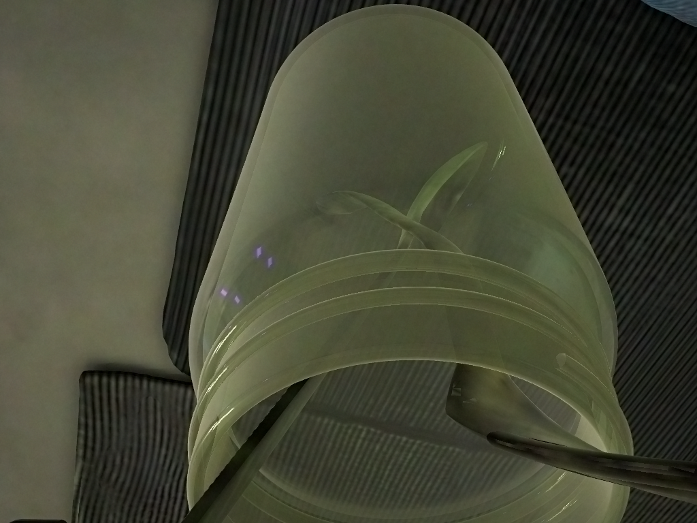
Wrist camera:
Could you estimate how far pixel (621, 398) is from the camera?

~10.6 inches

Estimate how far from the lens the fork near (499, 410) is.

~2.9 inches

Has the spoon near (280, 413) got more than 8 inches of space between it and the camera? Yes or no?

no

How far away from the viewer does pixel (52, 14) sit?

~7.5 inches

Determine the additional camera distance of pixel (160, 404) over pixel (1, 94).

~2.9 inches

